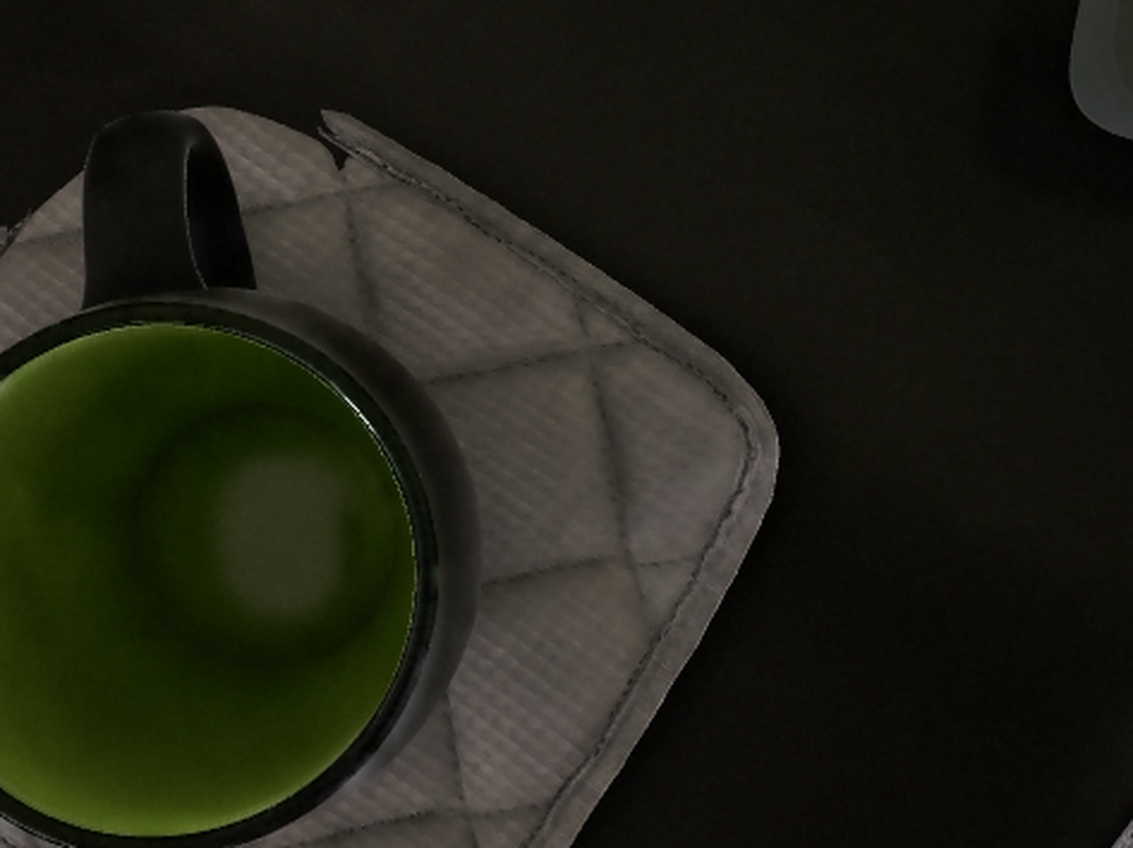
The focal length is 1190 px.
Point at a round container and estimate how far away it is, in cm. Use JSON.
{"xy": [135, 506], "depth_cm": 28.8}
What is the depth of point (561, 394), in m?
0.302
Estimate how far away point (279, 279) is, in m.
0.300
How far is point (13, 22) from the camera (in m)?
0.308
